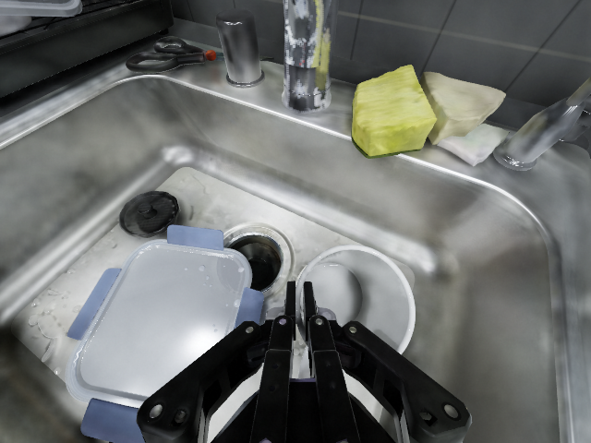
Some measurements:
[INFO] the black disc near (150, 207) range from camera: 30.2 cm
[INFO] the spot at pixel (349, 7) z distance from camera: 26.2 cm
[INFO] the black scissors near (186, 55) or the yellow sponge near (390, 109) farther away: The black scissors
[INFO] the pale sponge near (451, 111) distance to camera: 18.3 cm
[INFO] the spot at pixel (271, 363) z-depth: 9.5 cm
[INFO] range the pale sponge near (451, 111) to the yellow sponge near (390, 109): 4.9 cm
